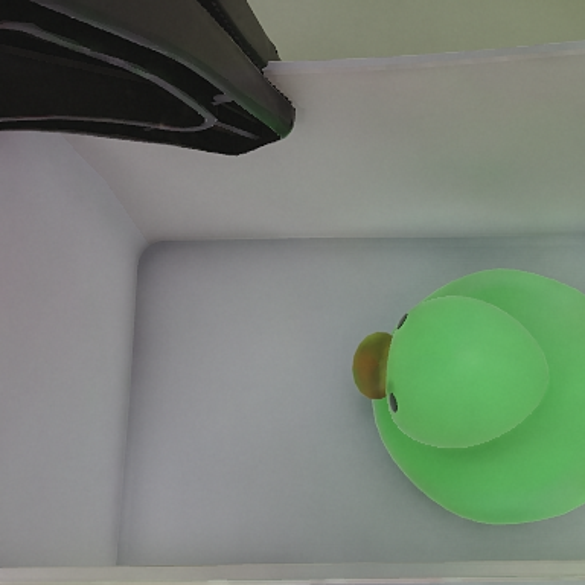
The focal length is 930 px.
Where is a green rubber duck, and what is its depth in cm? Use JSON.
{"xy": [489, 354], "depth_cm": 14.7}
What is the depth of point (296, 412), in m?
0.20
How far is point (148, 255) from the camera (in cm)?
21.1
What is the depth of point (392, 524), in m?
0.19
